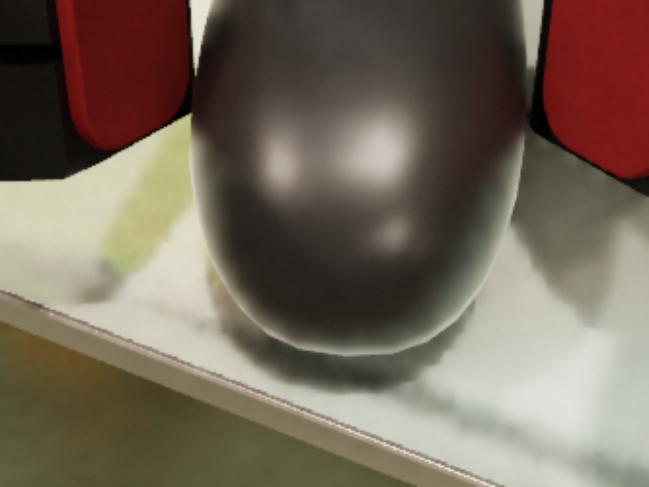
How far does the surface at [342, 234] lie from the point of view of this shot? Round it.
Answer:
about 13 centimeters
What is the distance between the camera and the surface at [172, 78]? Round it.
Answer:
about 15 centimeters
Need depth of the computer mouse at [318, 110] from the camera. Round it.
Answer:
about 13 centimeters
